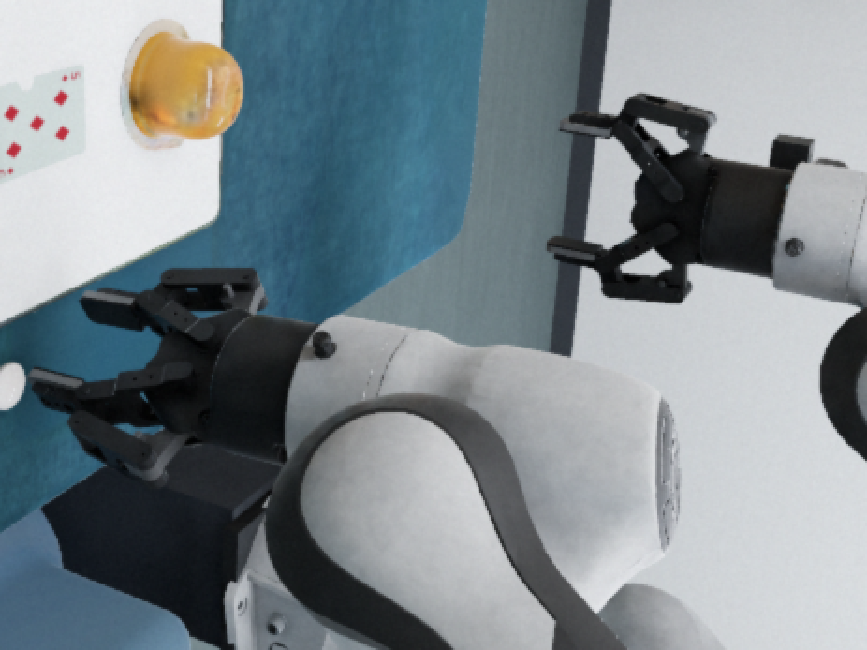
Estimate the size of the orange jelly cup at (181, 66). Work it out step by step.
Actual size ≈ 8.4 cm
Edges: (181, 24), (181, 145)
Size in the image = 145 - 24 = 121 px
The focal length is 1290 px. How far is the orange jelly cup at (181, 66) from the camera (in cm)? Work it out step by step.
Depth = focal length * actual size / size in the image = 1290 * 8.4 / 121 = 89.6 cm
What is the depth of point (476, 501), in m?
0.469
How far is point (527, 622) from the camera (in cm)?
44.3
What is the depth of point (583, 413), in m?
0.563
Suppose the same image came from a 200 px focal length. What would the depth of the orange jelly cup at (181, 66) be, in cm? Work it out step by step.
Depth = focal length * actual size / size in the image = 200 * 8.4 / 121 = 13.9 cm
